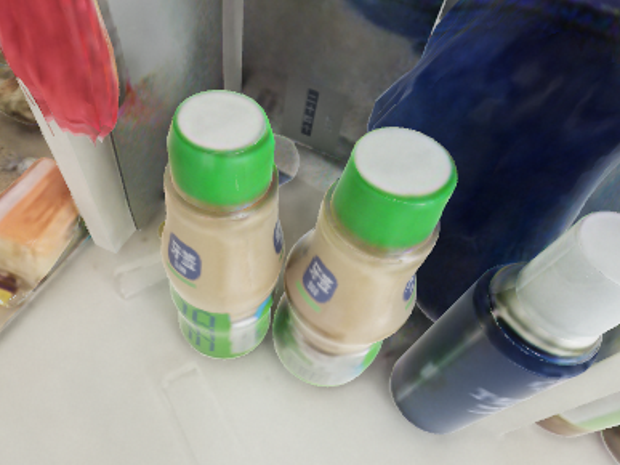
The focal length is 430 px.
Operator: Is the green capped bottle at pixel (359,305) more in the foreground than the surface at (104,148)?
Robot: yes
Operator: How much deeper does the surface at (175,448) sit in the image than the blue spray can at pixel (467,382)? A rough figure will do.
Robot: 3 cm
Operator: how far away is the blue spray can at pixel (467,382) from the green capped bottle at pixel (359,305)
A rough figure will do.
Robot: 6 cm
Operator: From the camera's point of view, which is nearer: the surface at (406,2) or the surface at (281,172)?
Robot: the surface at (406,2)
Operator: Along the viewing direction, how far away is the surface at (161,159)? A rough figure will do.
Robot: 30 cm
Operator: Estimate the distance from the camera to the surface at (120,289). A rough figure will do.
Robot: 28 cm
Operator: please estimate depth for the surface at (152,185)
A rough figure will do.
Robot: 30 cm
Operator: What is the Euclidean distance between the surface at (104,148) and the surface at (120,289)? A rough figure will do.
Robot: 10 cm
